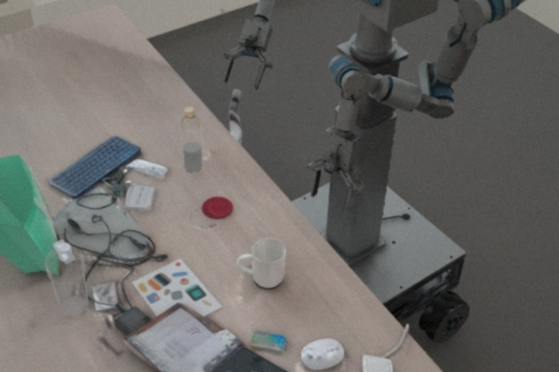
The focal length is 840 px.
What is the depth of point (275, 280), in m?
2.168
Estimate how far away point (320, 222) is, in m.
2.982
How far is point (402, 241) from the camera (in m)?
2.931
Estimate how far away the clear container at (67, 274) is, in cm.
204.0
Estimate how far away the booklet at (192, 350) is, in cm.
212.1
